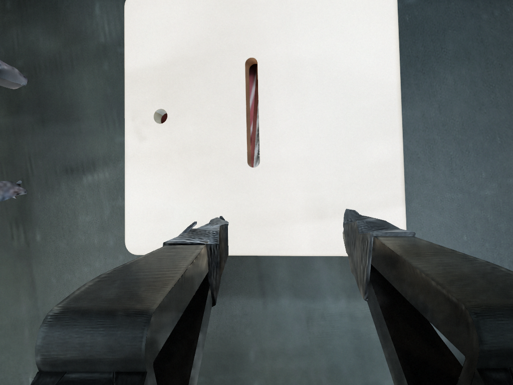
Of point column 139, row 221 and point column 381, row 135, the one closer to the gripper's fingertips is point column 381, row 135.
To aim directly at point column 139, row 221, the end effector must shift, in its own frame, down.
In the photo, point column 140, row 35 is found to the left of the gripper.
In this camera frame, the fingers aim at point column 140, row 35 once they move up.
